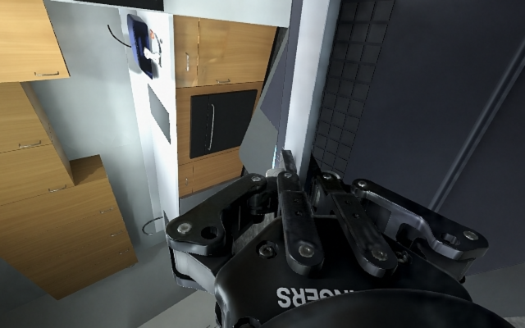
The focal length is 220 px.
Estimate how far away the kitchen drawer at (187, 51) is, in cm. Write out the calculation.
Actual span ≈ 14.4 cm
Edges: (173, 51), (197, 51)
Span in pixels = 197 - 173 = 24 px
Distance = focal length × actual span / span in pixels = 220 × 14.4 / 24 = 132.0 cm
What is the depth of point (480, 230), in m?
0.236
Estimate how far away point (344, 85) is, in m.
0.268
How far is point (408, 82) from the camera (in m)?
0.216
